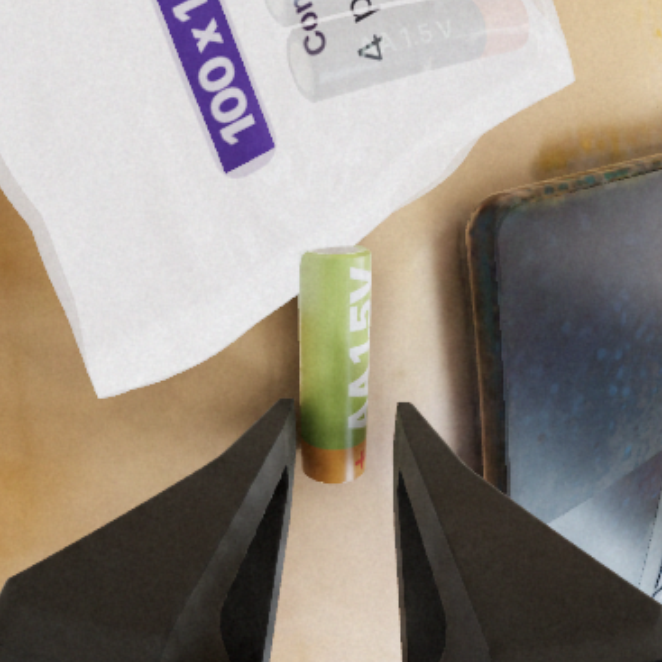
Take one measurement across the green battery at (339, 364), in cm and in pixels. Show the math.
True size ≈ 1.4 cm
Edge pixels: (299, 364), (369, 364)
Apparent size = 369 - 299 = 70 px
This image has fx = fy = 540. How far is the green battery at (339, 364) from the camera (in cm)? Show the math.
Distance = focal length × true size / apparent size = 540 × 1.4 / 70 = 10.8 cm
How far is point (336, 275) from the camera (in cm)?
10.0
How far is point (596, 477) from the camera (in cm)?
14.2
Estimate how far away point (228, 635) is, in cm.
8.0
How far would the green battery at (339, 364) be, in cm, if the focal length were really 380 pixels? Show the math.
Distance = focal length × true size / apparent size = 380 × 1.4 / 70 = 7.6 cm
